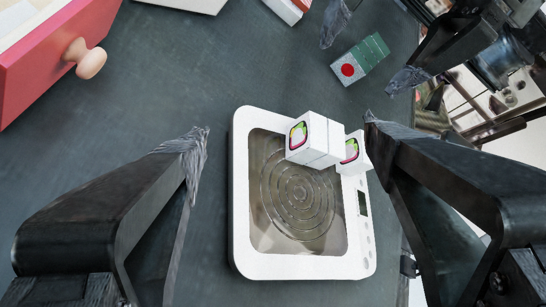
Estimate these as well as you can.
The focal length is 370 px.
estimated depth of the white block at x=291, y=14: 45.7 cm
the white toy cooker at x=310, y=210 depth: 34.8 cm
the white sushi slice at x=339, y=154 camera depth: 34.1 cm
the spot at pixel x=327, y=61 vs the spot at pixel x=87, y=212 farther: the spot at pixel x=327, y=61
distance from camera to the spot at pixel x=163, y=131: 32.3 cm
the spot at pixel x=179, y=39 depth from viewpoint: 36.5 cm
